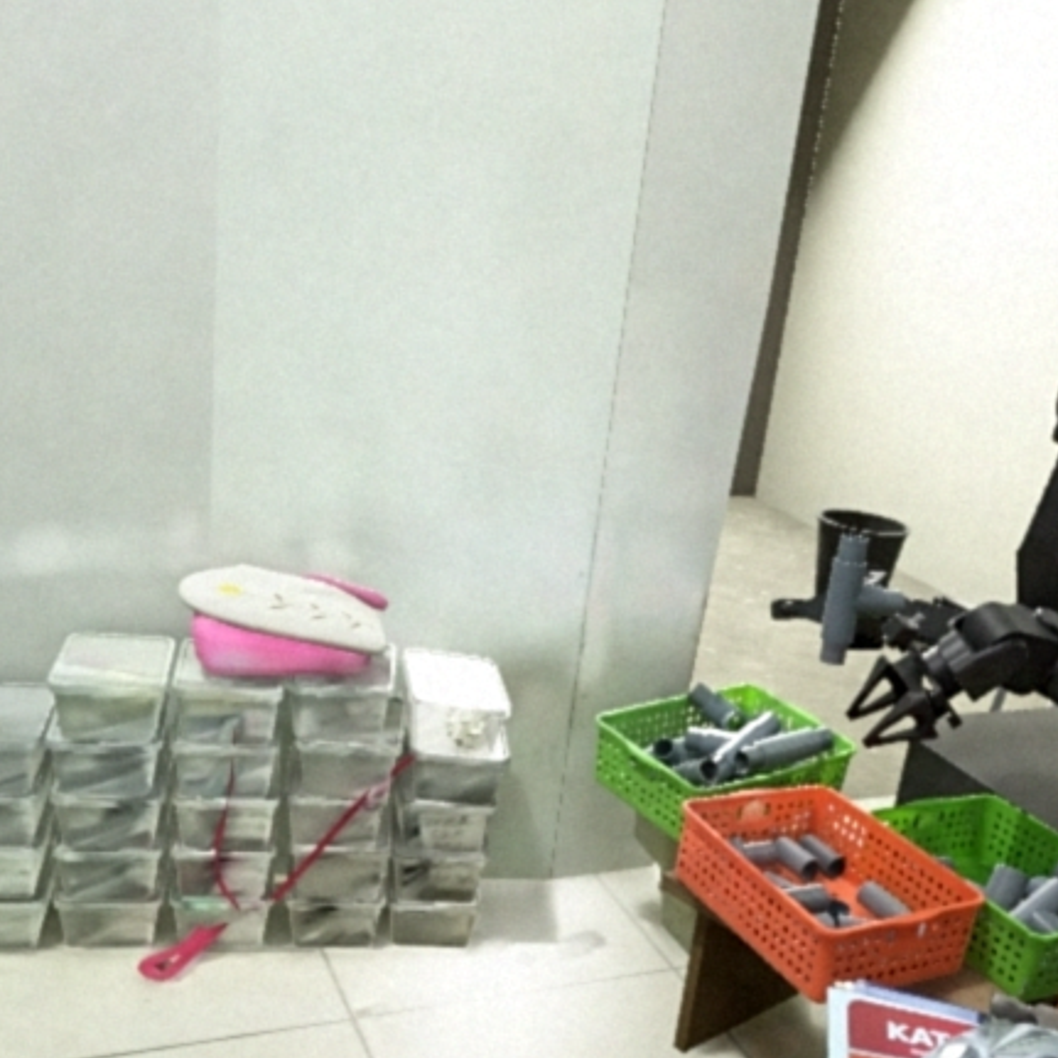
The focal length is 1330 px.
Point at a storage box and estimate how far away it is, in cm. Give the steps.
Location: (202, 705)
Edge pixels: (172, 685), (274, 715)
Size in pixels = √((274 - 172)² + (715 - 685)²) = 106 px
Real size ≈ 11.5 cm
Distance from the camera = focal length · real size / size in pixels = 1330 · 11.5 / 106 = 144.3 cm
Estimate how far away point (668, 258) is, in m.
1.605
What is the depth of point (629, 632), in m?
1.791
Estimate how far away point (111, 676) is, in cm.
148.7
